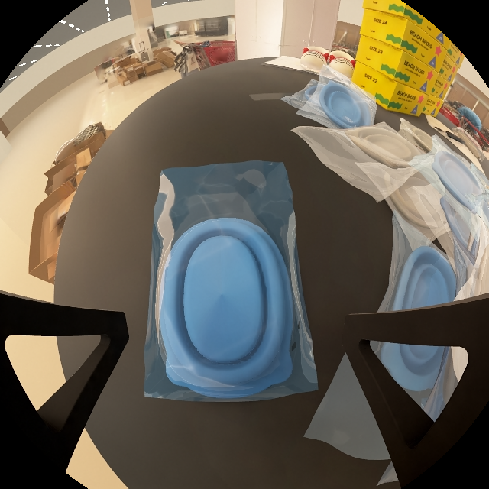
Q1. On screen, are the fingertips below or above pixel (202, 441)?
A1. above

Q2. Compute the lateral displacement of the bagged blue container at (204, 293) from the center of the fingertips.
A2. 2.2 cm left

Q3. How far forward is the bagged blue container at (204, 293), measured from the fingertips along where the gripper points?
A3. 5.2 cm

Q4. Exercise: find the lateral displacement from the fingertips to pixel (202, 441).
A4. 2.5 cm left

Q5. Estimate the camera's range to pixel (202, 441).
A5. 9.1 cm

